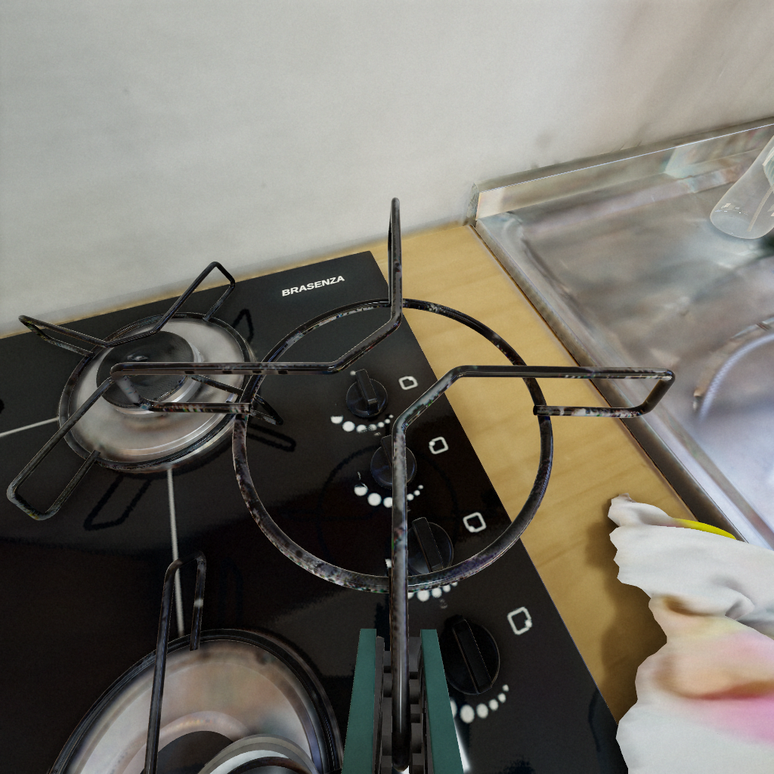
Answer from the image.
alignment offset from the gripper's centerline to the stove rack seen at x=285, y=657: 5.6 centimetres left, 9.5 centimetres down
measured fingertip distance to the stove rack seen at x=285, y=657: 12.6 centimetres
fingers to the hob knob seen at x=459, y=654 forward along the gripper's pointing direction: 6.7 centimetres
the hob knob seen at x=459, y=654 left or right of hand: right
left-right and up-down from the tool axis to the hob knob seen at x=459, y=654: 3.6 centimetres right, 10.1 centimetres down
